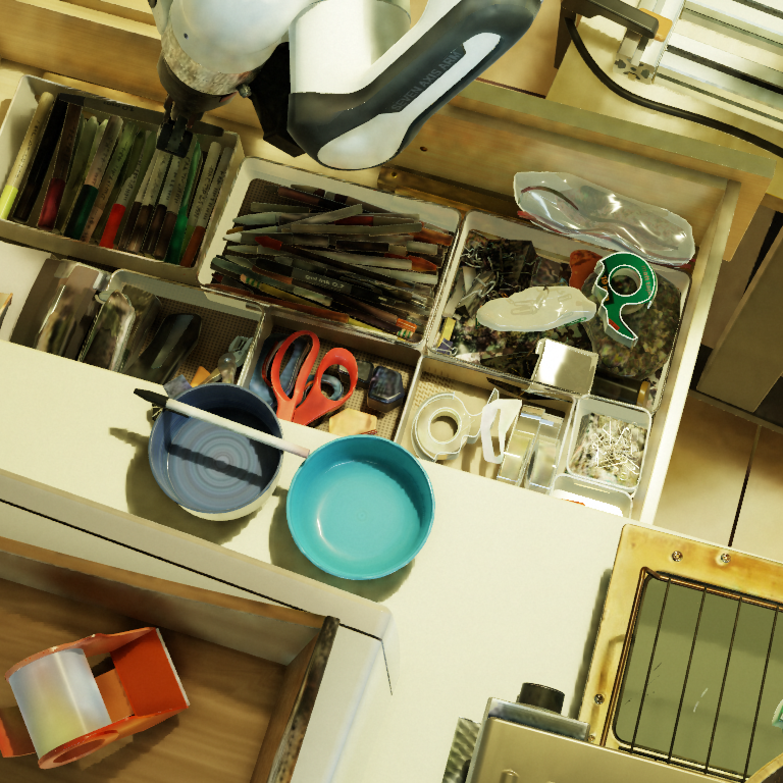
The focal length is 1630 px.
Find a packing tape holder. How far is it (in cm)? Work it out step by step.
Position in the image: (53, 705)
Edges: (61, 644), (103, 747)
Size in pixels = sqrt((103 - 61)^2 + (747 - 644)^2) = 111 px
Physical size ≈ 6.6 cm
Distance from the camera = focal length * physical size / size in pixels = 1630 * 6.6 / 111 = 96.9 cm
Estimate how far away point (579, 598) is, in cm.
131.0
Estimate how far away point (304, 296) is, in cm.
155.6
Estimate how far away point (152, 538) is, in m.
1.012
